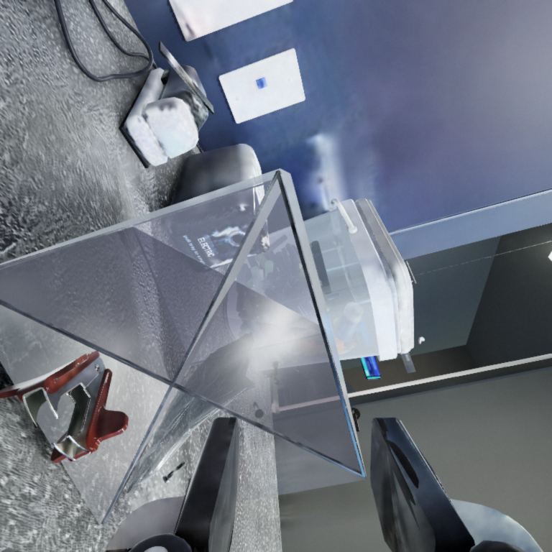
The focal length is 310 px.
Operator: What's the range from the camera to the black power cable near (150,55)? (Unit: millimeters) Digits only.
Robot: 359
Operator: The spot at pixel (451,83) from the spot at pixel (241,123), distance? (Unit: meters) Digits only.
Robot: 0.337
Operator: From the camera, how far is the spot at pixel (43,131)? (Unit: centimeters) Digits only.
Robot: 21.1
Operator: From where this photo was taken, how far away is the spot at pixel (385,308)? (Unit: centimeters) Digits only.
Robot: 40.1
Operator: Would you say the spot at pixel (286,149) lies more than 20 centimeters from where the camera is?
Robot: yes
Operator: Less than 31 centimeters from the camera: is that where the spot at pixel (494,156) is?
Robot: no
